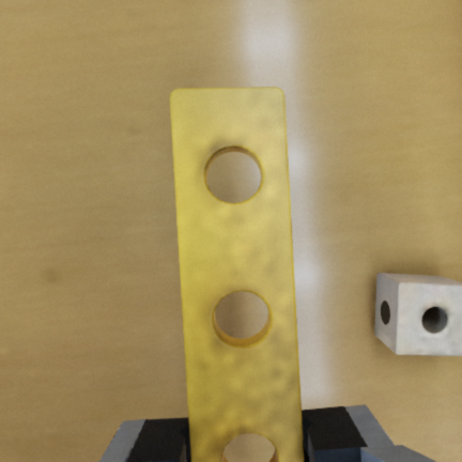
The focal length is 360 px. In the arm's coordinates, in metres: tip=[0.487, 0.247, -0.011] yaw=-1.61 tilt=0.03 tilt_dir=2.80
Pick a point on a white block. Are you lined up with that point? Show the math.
White block: pixel (437, 303)
Where the gripper would land: (243, 322)
Gap right in the picture ≈ 0.079 m
Gap up in the picture ≈ 0.011 m
Picture right, in the arm's axes = (cos(yaw), sin(yaw)) = (cos(-1.61), sin(-1.61)) = (-0.039, -0.999)
Picture up, in the arm's axes = (-sin(yaw), cos(yaw)) = (0.999, -0.039)
Move = gap right × picture right + gap up × picture up = 0.079 × (-0.039, -0.999) + 0.011 × (0.999, -0.039) = (0.008, -0.079) m
Goal = tip + move = (0.487, 0.247) + (0.008, -0.079) = (0.495, 0.168) m
Length of the move = √(0.008² + (-0.079)²) = 0.079 m
Lined up (within 0.02 m)? 0.079 ≥ 0.02, so no
